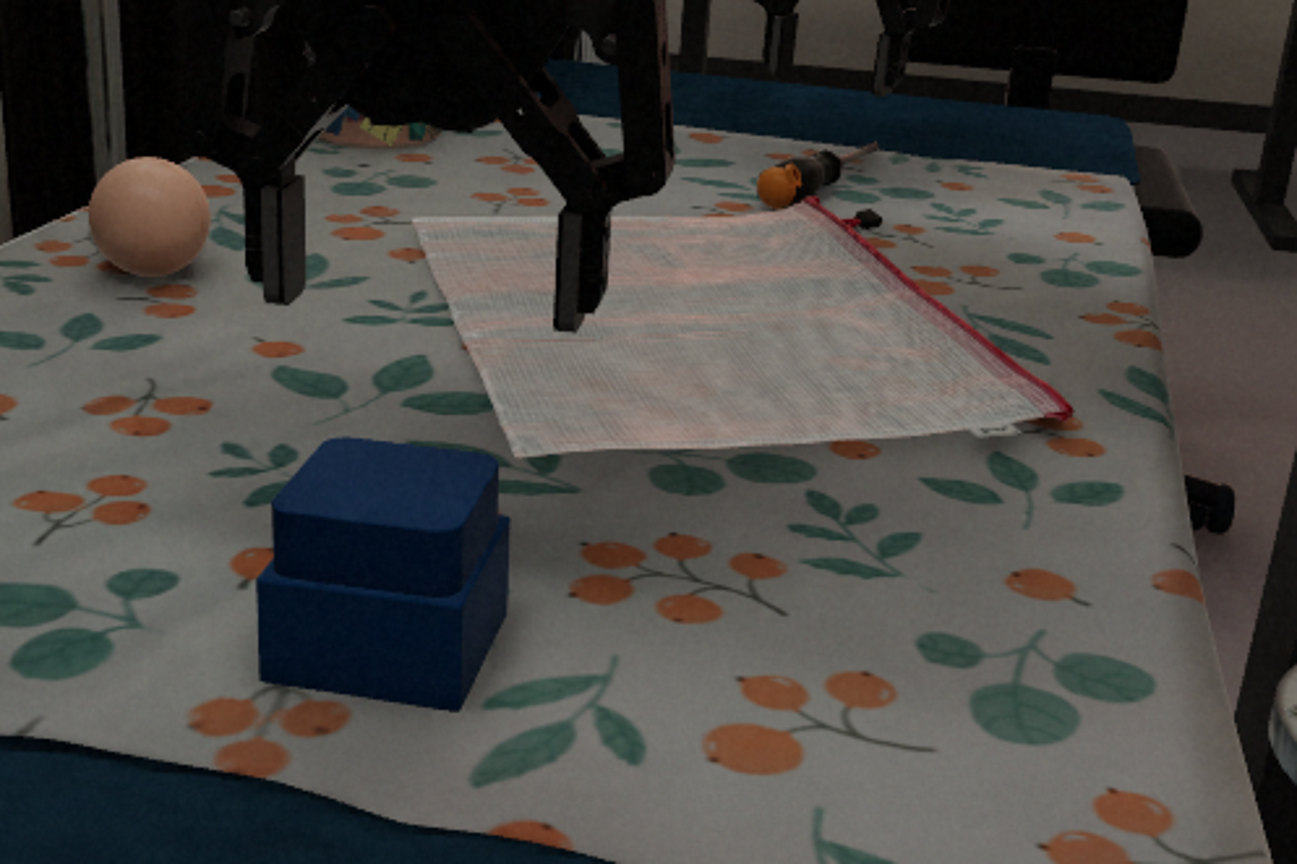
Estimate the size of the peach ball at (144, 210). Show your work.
Actual size ~ 5.9 cm
Edge pixels: (107, 173), (192, 259)
Size in the image = sqrt((192 - 107)**2 + (259 - 173)**2) = 121 px
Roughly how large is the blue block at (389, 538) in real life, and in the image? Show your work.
Actual size ~ 8.1 cm
Edge pixels: (365, 696), (404, 444)
Size in the image = sqrt((404 - 365)**2 + (696 - 444)**2) = 255 px
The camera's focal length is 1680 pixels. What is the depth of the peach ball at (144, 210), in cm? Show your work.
Distance from the camera = focal length * actual size / size in the image = 1680 * 5.9 / 121 = 81.9 cm
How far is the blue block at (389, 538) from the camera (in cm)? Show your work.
Distance from the camera = focal length * actual size / size in the image = 1680 * 8.1 / 255 = 53.4 cm
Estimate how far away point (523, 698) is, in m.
0.510
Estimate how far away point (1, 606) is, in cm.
54.4
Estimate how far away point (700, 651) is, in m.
0.542
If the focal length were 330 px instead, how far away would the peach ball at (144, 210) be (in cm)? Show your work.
Distance from the camera = focal length * actual size / size in the image = 330 * 5.9 / 121 = 16.1 cm
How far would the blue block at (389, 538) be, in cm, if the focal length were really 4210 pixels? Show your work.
Distance from the camera = focal length * actual size / size in the image = 4210 * 8.1 / 255 = 133.7 cm
